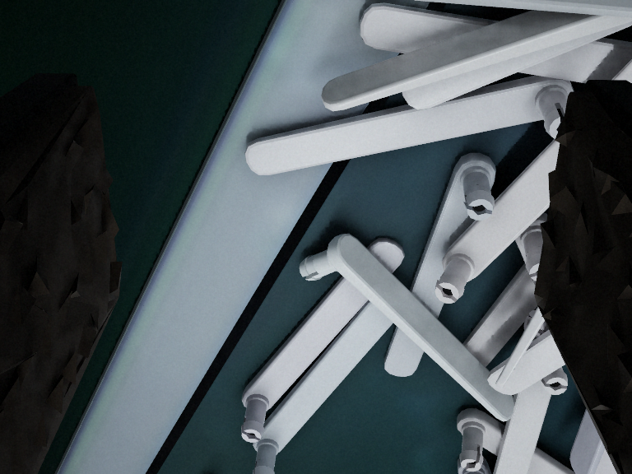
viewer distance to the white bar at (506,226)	9.6 in
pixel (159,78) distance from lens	9.8 in
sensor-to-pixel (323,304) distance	11.2 in
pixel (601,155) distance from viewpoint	2.6 in
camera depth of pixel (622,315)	2.4 in
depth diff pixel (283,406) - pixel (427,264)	1.9 in
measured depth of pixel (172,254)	11.1 in
